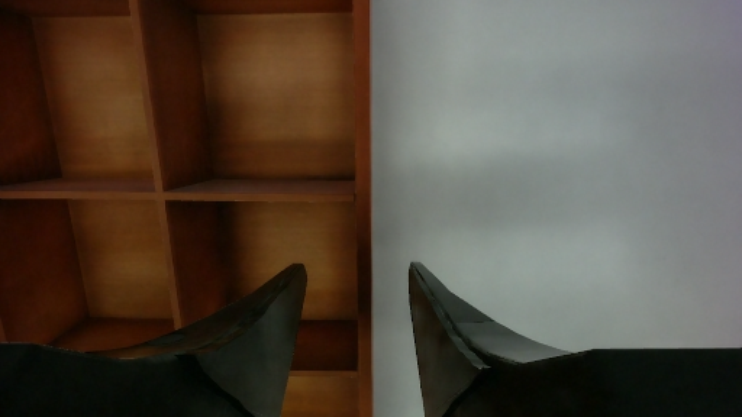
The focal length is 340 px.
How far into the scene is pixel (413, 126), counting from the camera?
~189 mm.
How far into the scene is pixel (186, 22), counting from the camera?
~159 mm.
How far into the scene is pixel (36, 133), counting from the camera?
~173 mm.
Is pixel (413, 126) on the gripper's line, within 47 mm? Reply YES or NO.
YES.
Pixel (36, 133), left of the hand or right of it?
Left.
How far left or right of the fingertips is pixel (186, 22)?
80 mm to the left.
